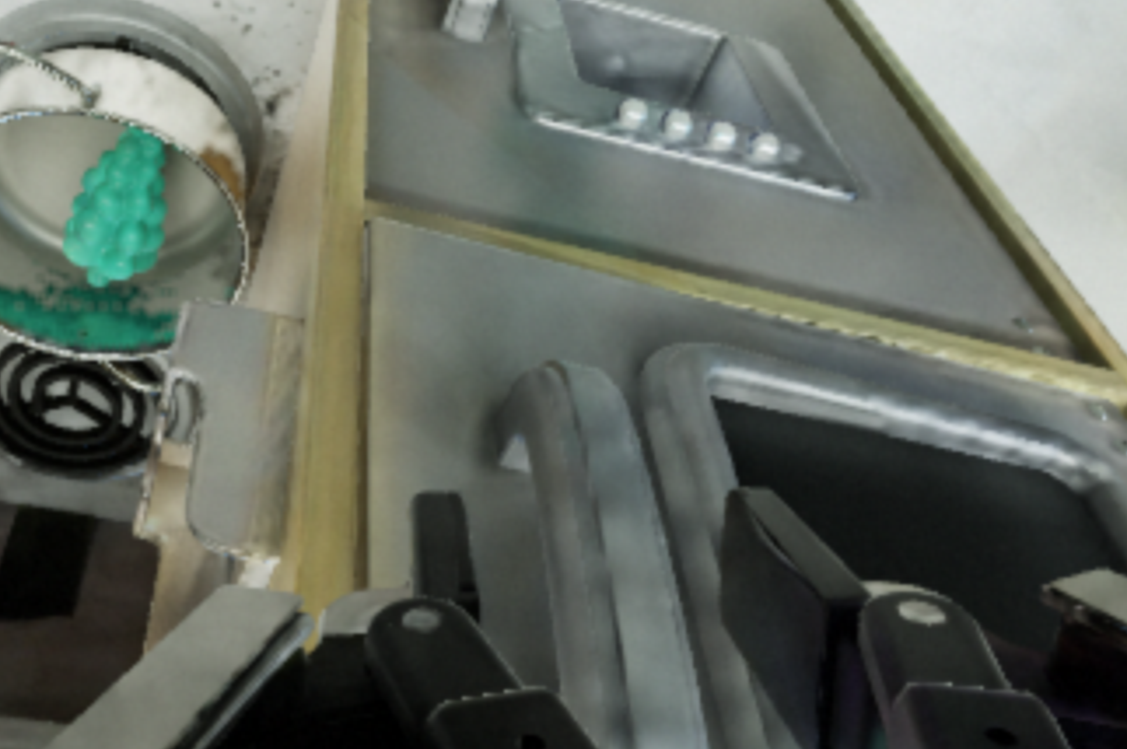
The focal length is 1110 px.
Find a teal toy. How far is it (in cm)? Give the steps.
Location: (120, 180)
Opposite edges: (77, 194), (164, 223)
Apparent span = √((164 − 77)² + (223 − 194)²) = 92 px
True span ≈ 3.9 cm
Distance = focal length × true span / apparent span = 1110 × 3.9 / 92 = 47.1 cm
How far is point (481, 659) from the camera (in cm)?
11.1
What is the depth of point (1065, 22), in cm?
109.8
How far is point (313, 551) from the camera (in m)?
0.217
